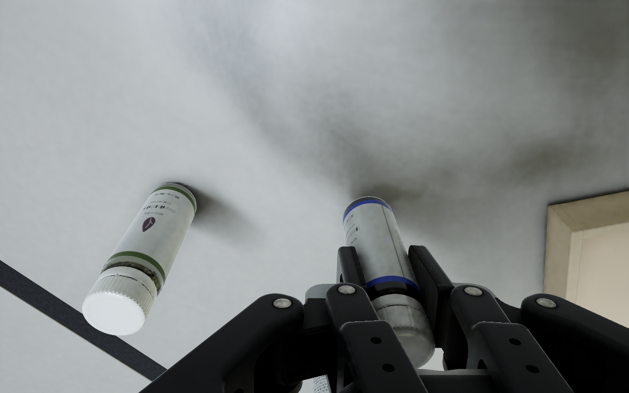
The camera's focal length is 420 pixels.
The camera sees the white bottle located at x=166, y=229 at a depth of 18.4 cm.
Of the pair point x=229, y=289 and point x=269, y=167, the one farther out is point x=229, y=289.
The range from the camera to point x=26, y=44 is 18.0 cm.
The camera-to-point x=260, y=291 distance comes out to 25.4 cm.
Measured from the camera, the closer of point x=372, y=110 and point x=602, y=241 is point x=372, y=110.
